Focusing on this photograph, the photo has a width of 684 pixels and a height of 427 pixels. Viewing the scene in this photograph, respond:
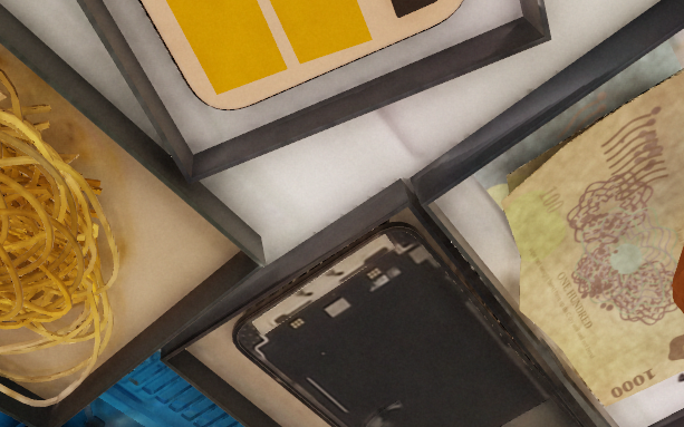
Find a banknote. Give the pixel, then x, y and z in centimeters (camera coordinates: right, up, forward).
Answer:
(617, 217), at (8.7, -0.1, 22.1)

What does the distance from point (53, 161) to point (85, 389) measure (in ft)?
0.289

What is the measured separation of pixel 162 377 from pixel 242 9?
0.139 metres

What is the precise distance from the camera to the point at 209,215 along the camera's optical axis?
191mm

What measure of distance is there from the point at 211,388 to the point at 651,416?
185mm

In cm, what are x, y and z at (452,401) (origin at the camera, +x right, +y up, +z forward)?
(4.3, -7.3, 26.9)

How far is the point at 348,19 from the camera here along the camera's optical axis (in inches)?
6.77

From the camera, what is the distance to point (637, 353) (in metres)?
0.255

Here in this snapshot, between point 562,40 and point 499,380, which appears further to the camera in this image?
point 499,380

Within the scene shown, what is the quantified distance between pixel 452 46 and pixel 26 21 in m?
0.110

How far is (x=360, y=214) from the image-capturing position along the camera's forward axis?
0.693 feet

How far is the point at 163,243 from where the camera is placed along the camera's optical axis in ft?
0.688

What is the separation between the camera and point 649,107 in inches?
7.48

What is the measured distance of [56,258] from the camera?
195mm

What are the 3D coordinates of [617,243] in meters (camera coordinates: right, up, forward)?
(0.090, -0.010, 0.229)

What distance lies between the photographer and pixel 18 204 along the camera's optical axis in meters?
0.189

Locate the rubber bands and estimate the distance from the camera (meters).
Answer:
[2,253], 0.176 meters

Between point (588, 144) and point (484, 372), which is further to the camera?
point (484, 372)

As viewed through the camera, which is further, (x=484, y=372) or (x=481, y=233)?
(x=484, y=372)
